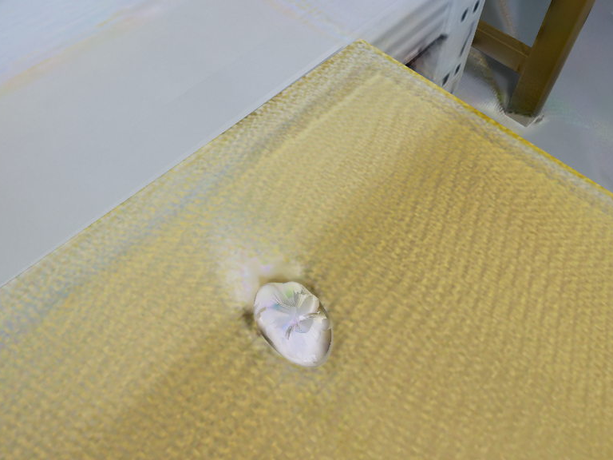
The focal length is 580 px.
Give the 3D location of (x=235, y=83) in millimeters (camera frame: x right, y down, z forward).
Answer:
(-36, -75, 297)

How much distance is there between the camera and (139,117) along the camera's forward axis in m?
0.282

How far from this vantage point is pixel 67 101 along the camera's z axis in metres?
0.287

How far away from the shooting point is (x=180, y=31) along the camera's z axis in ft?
1.045

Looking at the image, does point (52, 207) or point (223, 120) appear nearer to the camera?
point (52, 207)

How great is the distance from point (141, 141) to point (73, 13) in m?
0.105

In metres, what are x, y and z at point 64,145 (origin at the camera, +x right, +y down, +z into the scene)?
(-0.110, -0.038, 0.271)

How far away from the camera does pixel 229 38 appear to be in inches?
12.46

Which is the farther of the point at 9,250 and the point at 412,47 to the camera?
the point at 412,47

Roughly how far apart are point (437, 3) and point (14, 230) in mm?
291

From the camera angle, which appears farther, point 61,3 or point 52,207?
point 61,3

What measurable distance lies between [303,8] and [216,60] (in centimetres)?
6.6

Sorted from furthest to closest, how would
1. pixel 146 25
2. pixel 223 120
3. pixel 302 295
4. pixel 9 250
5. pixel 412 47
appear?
1. pixel 412 47
2. pixel 146 25
3. pixel 223 120
4. pixel 9 250
5. pixel 302 295

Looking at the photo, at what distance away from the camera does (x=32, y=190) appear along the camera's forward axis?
257mm

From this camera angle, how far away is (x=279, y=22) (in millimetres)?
326

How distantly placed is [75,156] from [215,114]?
6.6 centimetres

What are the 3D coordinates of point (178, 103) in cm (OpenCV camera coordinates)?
(-6.3, -6.2, 28.8)

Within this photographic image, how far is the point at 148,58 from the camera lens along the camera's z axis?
0.306 metres

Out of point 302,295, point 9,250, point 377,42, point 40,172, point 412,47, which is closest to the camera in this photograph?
point 302,295

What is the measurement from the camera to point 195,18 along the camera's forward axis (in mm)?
325

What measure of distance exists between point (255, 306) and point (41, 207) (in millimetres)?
160

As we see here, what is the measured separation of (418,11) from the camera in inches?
14.46

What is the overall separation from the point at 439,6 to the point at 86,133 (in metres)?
0.246
